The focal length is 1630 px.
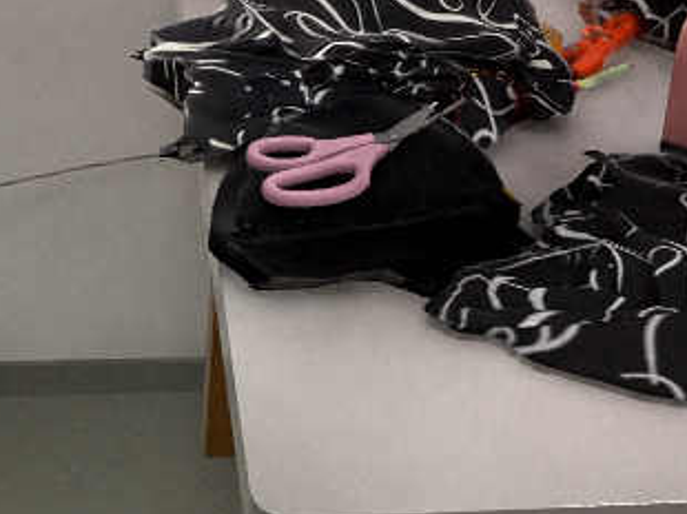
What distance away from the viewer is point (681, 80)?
937 mm

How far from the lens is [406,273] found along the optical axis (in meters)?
0.913

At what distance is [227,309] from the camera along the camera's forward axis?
2.910ft

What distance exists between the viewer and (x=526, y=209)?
998mm

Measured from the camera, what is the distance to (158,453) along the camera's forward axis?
1972 mm

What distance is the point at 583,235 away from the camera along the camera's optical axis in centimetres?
93.3

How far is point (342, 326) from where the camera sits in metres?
0.883

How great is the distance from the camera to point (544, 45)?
1095 mm

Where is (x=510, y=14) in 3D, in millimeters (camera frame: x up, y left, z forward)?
(166, -114, 1105)

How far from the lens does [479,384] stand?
2.799ft

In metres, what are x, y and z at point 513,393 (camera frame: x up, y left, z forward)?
(-0.071, -0.088, 0.850)

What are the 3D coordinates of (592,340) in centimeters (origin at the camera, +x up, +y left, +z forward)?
(-4.5, -13.5, 87.9)
